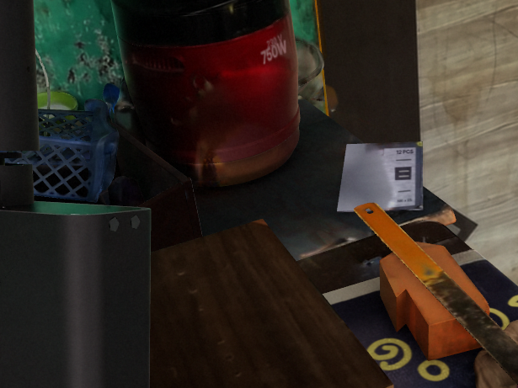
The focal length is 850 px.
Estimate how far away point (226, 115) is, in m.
0.916
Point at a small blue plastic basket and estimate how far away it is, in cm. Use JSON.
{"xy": [100, 139], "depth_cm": 78.4}
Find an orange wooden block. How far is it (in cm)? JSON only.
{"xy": [443, 329], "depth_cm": 68.9}
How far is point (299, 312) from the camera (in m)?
0.557
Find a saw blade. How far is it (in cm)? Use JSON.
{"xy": [484, 335], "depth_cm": 66.4}
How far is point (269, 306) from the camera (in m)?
0.565
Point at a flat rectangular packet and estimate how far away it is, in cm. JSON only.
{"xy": [394, 175], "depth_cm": 96.4}
